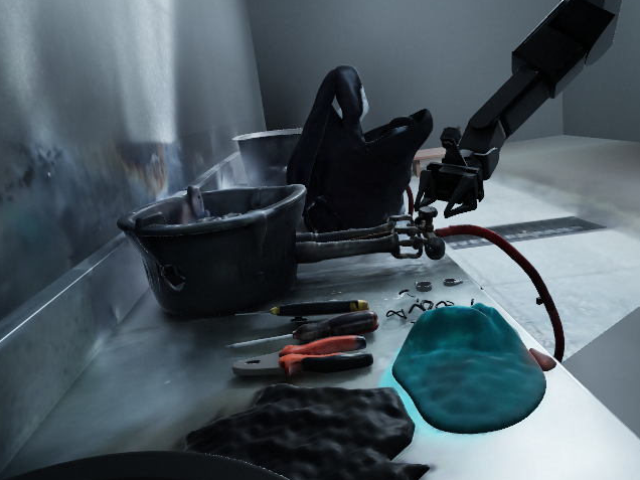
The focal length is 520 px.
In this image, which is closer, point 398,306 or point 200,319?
point 398,306

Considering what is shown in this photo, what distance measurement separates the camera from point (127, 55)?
1.187 metres

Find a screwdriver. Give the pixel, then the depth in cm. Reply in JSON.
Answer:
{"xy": [346, 327], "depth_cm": 67.6}

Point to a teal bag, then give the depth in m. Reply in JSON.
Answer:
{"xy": [476, 392], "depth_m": 0.507}

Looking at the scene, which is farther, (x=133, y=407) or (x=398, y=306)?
(x=398, y=306)

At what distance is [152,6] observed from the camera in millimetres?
1482

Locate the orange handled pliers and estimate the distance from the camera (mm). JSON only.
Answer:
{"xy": [324, 358], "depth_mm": 600}

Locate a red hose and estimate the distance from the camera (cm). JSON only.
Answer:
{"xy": [456, 228], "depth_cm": 91.9}

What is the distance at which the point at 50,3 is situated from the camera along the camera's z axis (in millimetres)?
823

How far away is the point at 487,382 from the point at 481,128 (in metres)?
0.587

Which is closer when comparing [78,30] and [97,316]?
[97,316]

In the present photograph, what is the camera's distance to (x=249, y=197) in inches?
41.09

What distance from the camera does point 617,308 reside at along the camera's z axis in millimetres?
1675

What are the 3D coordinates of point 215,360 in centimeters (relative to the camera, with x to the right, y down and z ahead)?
(-13.6, 15.8, 67.5)

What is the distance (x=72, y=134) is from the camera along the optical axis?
2.767ft

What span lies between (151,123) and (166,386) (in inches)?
34.46

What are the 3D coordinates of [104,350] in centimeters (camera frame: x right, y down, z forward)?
(-31.7, 16.2, 75.1)

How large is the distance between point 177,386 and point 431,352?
0.302 meters

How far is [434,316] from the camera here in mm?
603

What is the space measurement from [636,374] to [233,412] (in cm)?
70.8

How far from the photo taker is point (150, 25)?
143.1 cm

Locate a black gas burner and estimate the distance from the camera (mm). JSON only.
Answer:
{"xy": [219, 229], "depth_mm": 745}
